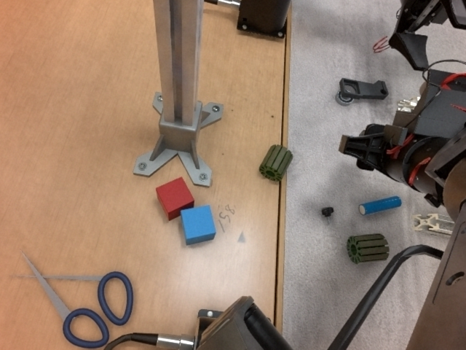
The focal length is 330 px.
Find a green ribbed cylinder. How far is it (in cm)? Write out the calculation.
Pixel: (277, 162)
Opposite edges: (267, 178), (284, 147)
Size in pixels = sqrt((284 - 267)**2 + (178 - 147)**2) = 35 px
Real size ~ 5.6 cm
Distance from the camera = focal length * real size / size in pixels = 330 * 5.6 / 35 = 52.8 cm
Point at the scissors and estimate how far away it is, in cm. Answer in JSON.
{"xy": [67, 332], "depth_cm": 40.0}
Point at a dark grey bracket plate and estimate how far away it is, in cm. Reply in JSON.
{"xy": [374, 90], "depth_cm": 60.7}
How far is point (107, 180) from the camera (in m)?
0.491
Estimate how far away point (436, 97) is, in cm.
31.0
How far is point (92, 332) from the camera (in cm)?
41.0
